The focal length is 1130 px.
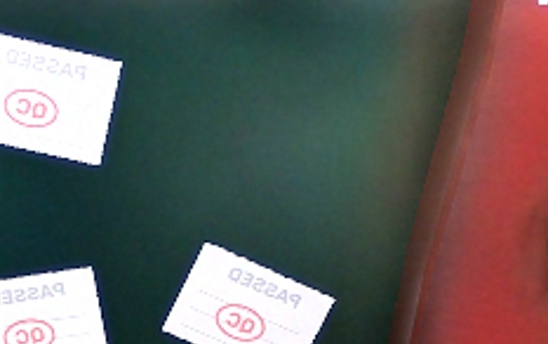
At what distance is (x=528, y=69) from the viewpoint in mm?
323

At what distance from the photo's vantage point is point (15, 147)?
349mm

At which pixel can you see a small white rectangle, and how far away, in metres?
(274,328), 0.368 metres

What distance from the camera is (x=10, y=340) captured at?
0.36m

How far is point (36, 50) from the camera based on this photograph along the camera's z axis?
0.34 metres

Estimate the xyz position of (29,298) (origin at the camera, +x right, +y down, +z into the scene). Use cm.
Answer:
(-7.9, 4.1, 36.0)

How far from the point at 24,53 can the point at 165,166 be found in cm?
5.6

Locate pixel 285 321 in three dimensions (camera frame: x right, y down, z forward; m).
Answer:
(0.004, 0.049, 0.368)

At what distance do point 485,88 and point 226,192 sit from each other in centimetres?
8.7

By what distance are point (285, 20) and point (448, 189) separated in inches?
2.78

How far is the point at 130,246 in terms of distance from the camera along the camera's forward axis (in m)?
0.36

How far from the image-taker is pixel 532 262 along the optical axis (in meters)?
0.34

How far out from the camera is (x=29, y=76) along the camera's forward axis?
342mm

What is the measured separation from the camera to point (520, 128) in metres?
0.33

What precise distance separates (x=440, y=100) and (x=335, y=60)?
36 millimetres
